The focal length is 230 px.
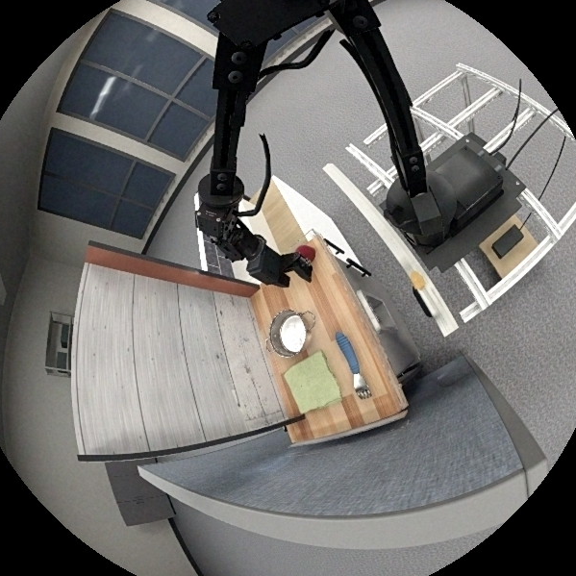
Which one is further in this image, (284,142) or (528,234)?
(284,142)

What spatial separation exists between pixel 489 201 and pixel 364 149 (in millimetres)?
1115

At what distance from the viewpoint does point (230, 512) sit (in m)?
0.191

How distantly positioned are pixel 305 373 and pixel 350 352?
0.107 m

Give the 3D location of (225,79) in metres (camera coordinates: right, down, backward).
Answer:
(-0.038, -0.129, -0.092)

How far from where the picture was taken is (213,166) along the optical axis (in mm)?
172

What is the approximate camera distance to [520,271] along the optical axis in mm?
225

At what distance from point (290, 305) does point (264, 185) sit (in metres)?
0.338

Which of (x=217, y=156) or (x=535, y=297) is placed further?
(x=535, y=297)

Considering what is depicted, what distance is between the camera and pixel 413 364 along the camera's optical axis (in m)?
0.775

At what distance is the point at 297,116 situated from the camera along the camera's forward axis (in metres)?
1.584

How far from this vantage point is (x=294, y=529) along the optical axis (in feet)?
0.436

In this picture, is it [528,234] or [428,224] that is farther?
[528,234]

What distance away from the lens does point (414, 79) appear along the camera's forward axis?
88.6cm

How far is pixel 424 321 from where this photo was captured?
0.801m

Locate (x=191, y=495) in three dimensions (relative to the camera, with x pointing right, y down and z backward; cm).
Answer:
(-16.9, 37.5, -25.4)

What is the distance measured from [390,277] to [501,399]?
81.7 cm
